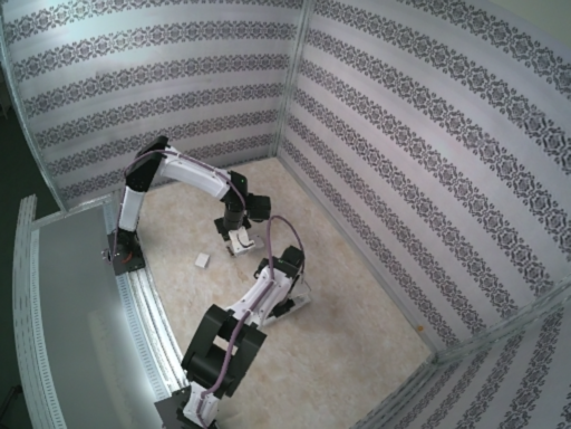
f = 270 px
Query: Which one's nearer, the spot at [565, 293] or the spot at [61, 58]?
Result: The spot at [565, 293].
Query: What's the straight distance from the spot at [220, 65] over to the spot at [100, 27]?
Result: About 0.454 meters.
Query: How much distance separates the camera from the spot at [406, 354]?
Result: About 0.743 meters.
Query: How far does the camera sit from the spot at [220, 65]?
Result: About 0.844 meters.
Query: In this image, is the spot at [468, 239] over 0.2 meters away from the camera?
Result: Yes.
